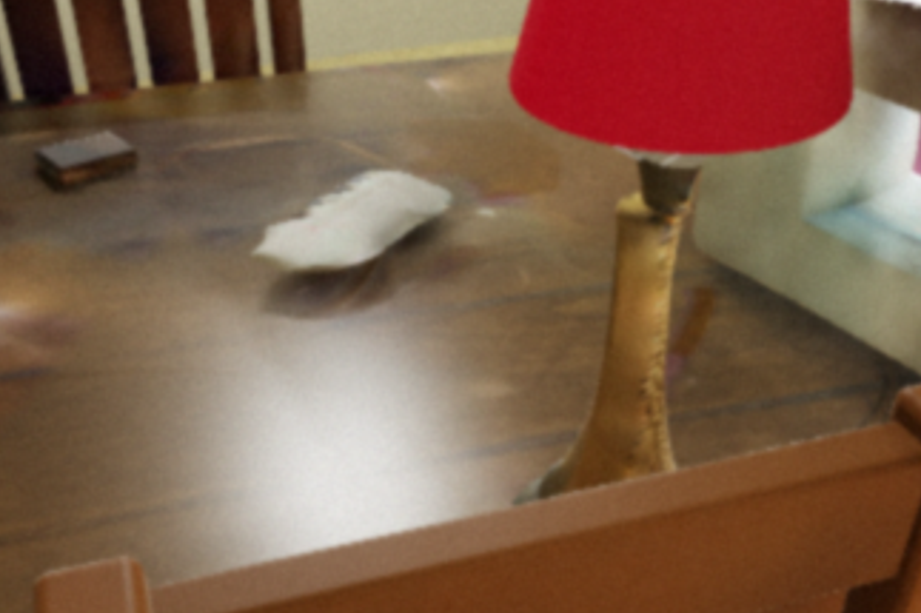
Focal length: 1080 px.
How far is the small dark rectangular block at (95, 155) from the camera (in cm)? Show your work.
Physical span ≈ 9.4 cm
Edge pixels: (45, 168), (130, 147)
Span in the image = √((130 − 45)² + (168 − 147)²) = 88 px
Distance from the camera = focal length × physical span ÷ span in the image = 1080 × 9.4 ÷ 88 = 115.4 cm
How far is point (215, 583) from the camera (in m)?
0.420
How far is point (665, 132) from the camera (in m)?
0.485
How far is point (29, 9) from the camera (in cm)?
136.6
